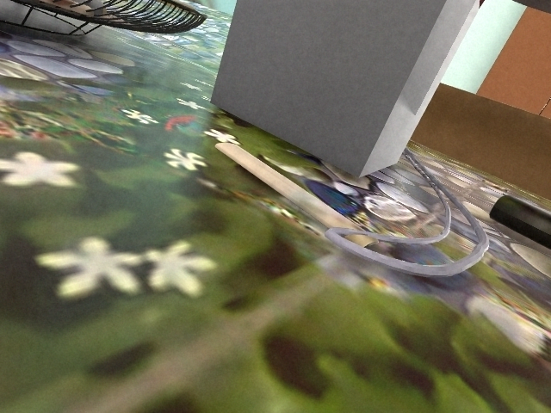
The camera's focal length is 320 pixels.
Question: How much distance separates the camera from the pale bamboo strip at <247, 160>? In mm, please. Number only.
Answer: 161

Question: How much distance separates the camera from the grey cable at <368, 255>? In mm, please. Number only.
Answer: 112

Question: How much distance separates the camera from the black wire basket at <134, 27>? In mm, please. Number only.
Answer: 289

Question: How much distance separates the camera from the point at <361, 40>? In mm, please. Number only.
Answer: 199

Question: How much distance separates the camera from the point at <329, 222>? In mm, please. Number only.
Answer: 129

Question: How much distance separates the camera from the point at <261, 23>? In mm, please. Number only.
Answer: 231

